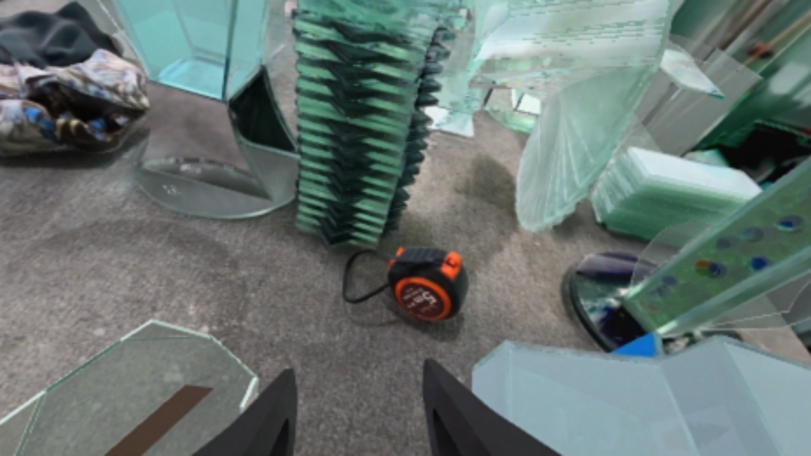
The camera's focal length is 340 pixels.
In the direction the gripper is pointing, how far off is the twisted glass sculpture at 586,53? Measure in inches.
8.4 in ahead.
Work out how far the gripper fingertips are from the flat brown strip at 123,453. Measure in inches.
Looks like 7.8 in.
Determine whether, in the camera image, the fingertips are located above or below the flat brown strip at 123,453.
The fingertips appear above the flat brown strip at 123,453 in the camera image.
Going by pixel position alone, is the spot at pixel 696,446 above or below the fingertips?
The spot at pixel 696,446 appears below the fingertips in the camera image.
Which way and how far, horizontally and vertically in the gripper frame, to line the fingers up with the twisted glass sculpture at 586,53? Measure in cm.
The gripper should go 17.2 cm right and 10.9 cm up.
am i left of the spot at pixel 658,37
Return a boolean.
True
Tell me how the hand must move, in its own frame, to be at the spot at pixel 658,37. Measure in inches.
The hand-frame displacement from the fingertips to the spot at pixel 658,37 is 7.4 in right, 4.5 in up and 6.7 in forward.
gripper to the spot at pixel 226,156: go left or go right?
The answer is left.
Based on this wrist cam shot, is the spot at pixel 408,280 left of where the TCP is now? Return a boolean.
False
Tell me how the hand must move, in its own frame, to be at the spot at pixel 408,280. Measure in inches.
The TCP reaches the spot at pixel 408,280 after a tool-frame translation of 1.8 in right, 2.2 in down and 6.8 in forward.
